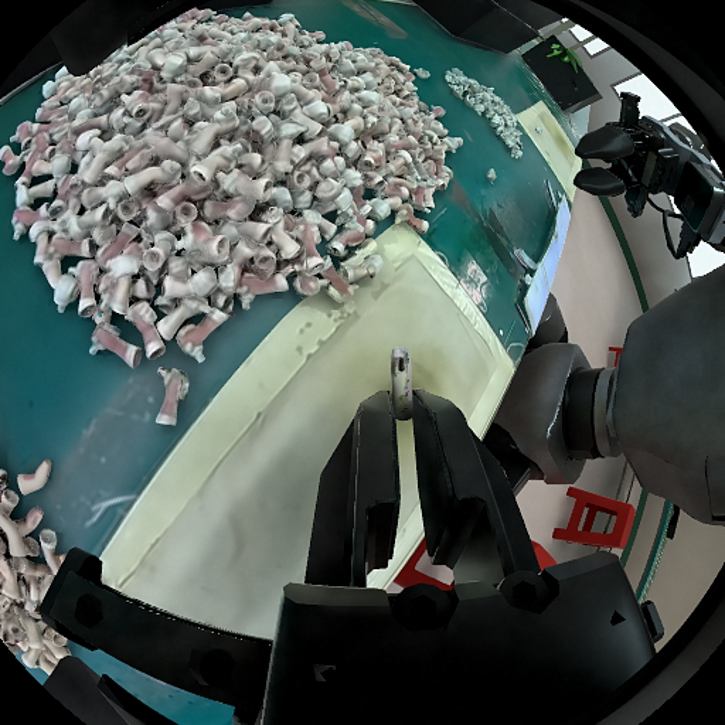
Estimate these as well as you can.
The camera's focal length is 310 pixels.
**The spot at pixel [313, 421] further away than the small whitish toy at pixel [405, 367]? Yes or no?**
yes

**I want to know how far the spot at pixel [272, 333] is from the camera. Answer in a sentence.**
From where the picture was taken, the spot at pixel [272, 333] is about 0.135 m away.

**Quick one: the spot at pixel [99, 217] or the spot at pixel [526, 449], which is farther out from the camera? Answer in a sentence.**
Of the spot at pixel [526, 449] and the spot at pixel [99, 217], the one farther from the camera is the spot at pixel [526, 449].

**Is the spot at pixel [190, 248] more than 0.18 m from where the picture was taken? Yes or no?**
no

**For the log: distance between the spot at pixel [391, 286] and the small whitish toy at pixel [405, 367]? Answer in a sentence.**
From the spot at pixel [391, 286] to the small whitish toy at pixel [405, 367] it is 0.085 m.

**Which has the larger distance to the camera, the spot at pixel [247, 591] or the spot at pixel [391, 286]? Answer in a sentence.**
Of the spot at pixel [247, 591] and the spot at pixel [391, 286], the one sitting further away is the spot at pixel [391, 286].

